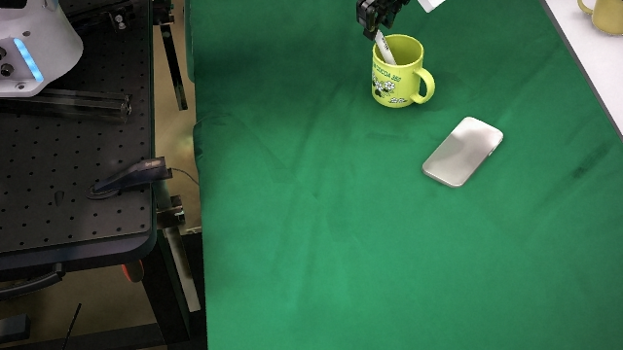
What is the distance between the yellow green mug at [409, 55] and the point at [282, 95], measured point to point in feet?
0.8 ft
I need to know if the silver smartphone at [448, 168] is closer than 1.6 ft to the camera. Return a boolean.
false
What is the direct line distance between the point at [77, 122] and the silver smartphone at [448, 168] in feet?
1.9 ft
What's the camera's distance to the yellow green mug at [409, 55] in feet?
4.2 ft
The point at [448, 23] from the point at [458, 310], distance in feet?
2.1 ft
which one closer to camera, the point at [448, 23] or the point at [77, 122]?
the point at [77, 122]
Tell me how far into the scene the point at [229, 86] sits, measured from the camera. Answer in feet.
4.3 ft
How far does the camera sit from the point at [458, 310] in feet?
3.3 ft
